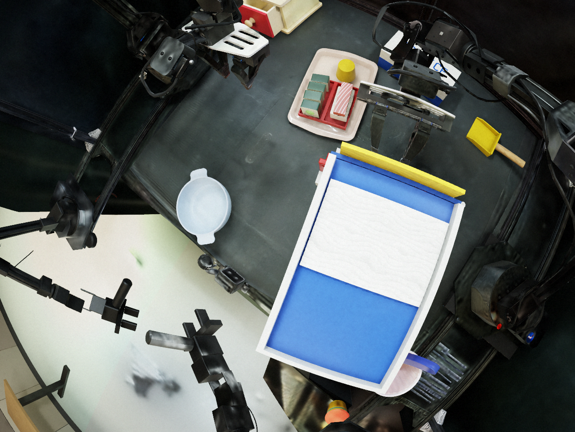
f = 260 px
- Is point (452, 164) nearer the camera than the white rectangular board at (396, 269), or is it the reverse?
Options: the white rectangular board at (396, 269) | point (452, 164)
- the white rectangular board at (396, 269)
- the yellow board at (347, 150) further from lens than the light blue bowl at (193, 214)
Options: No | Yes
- No
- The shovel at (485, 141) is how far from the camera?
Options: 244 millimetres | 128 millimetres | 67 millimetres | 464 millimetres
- 464 millimetres
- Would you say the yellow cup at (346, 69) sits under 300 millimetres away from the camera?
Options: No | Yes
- No
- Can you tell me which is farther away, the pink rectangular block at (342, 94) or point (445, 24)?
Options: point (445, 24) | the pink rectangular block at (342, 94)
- the pink rectangular block at (342, 94)
